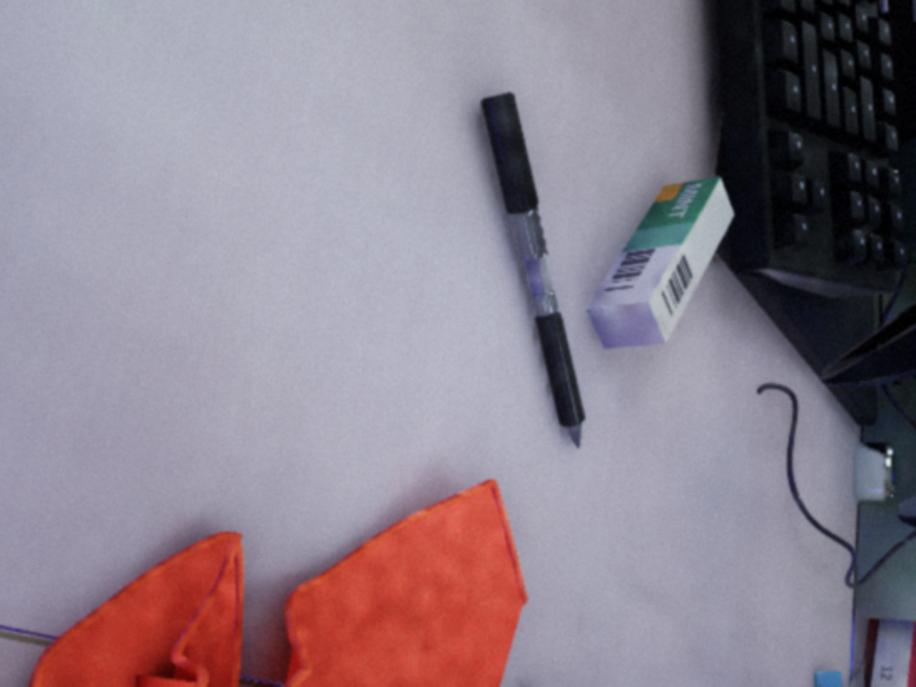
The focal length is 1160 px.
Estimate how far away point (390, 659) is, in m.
0.319
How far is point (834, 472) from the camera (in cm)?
65.1
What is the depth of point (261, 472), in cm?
30.3
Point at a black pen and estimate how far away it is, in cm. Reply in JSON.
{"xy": [525, 221], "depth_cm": 39.9}
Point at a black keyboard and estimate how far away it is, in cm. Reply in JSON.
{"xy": [776, 42], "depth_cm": 53.0}
